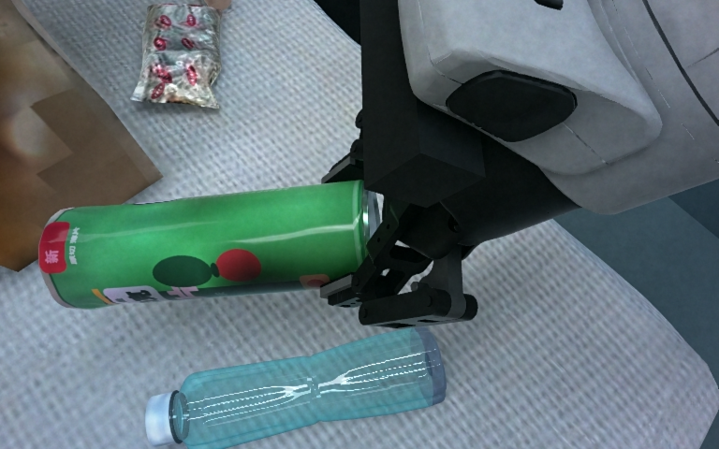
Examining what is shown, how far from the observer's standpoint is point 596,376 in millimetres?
429

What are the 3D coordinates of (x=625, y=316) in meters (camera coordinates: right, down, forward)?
(0.257, 0.089, 0.454)

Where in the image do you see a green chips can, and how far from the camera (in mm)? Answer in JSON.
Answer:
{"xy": [217, 251], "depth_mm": 277}

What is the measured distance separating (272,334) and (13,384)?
219 mm

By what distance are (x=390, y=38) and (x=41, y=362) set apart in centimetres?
42.4

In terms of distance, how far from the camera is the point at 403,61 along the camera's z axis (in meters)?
0.137

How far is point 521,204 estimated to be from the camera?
0.174m

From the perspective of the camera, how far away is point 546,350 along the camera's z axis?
43.6 cm

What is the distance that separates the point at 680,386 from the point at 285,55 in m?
0.534

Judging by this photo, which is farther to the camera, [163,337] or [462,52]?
[163,337]

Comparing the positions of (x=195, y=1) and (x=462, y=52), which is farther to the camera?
(x=195, y=1)

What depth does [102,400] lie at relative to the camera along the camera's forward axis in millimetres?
397

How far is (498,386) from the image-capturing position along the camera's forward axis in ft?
1.379

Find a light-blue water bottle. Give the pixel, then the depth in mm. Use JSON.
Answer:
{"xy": [340, 381], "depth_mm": 358}

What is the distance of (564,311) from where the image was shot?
17.82 inches

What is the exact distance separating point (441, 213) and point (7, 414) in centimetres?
40.7

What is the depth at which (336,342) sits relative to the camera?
428mm

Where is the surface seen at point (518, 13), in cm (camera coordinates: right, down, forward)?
(3.9, -5.2, 11.7)
